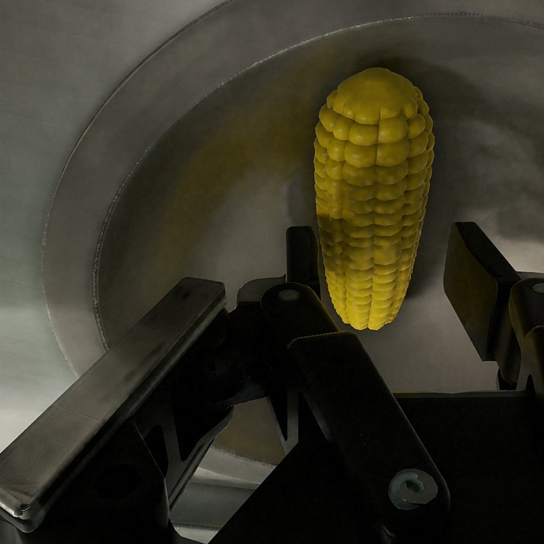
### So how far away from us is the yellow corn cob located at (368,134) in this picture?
5.4 inches

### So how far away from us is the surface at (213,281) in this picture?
4.7 inches

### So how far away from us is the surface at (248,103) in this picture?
6.0 inches

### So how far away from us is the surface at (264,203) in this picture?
7.3 inches

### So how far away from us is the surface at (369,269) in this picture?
6.6 inches

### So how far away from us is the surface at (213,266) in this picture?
7.4 inches

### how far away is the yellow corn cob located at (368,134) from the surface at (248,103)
1.3 inches

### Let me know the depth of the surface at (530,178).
6.7 inches

